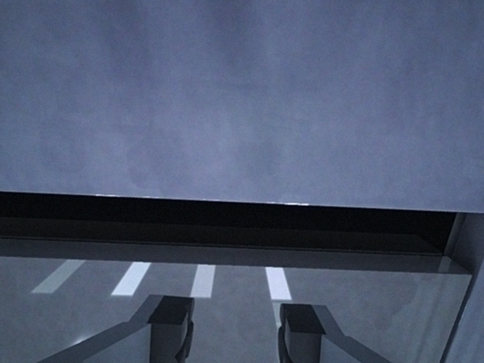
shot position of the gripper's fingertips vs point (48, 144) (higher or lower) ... Lower.
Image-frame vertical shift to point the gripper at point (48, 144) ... Up.
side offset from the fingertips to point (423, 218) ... 13cm to the right.
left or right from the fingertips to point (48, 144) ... Left.
